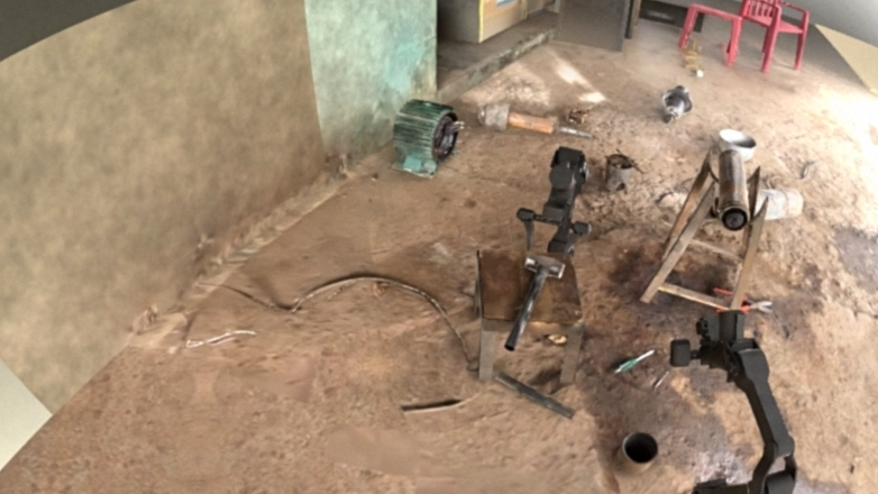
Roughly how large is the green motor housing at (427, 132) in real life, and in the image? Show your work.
True size: about 33.0 cm
Endpoints: (419, 176), (434, 102)
Size in pixels = sqrt((434 - 419)^2 + (176 - 102)^2) = 76 px
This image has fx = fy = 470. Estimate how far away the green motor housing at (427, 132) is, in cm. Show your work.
Depth = focal length * true size / size in pixels = 470 * 33.0 / 76 = 204.1 cm
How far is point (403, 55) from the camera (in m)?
2.196
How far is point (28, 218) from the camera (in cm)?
82.0
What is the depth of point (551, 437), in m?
1.145
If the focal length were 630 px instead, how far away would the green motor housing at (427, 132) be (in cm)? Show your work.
Depth = focal length * true size / size in pixels = 630 * 33.0 / 76 = 273.6 cm
